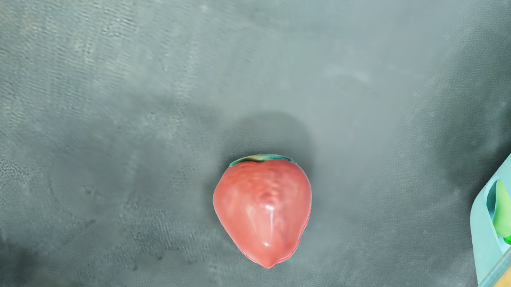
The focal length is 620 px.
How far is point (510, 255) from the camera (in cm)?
20.5
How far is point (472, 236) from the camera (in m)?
0.29
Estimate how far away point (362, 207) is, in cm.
31.5
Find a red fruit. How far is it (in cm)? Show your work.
Pixel: (259, 186)
Endpoints: (237, 159), (295, 246)
Span in pixels = sqrt((295 - 237)**2 + (246 - 159)**2) = 105 px
Actual span ~ 4.7 cm
Depth = focal length * actual span / span in pixels = 620 * 4.7 / 105 = 27.8 cm
